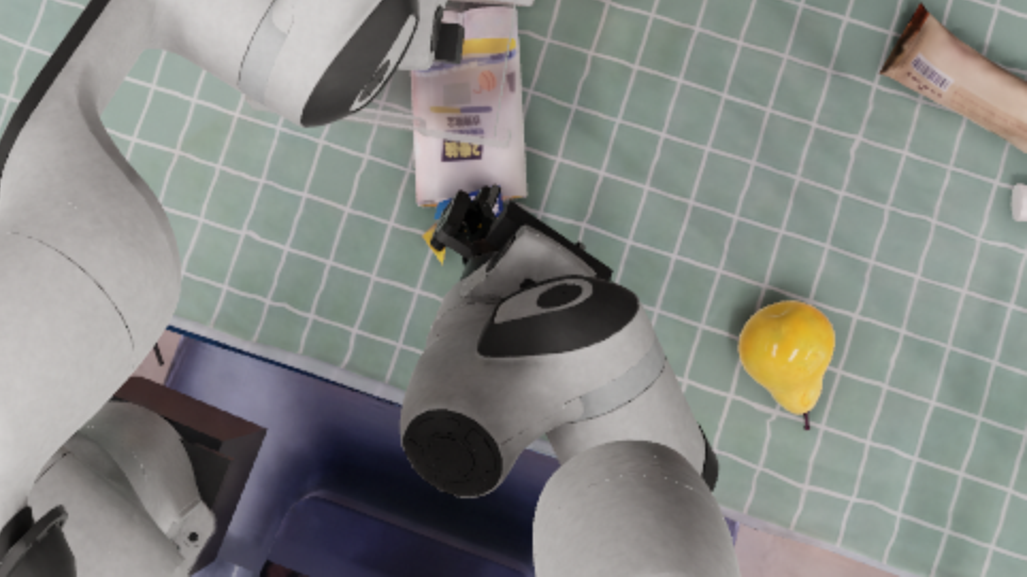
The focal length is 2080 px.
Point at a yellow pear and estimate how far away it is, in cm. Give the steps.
Position in the image: (772, 352)
Edge pixels: (754, 313), (822, 381)
Apparent size = √((822 - 754)² + (381 - 313)²) = 96 px
Physical size ≈ 7.6 cm
Distance from the camera = focal length · physical size / apparent size = 2080 · 7.6 / 96 = 164.7 cm
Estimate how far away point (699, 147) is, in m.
1.769
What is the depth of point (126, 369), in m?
1.100
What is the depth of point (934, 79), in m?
1.732
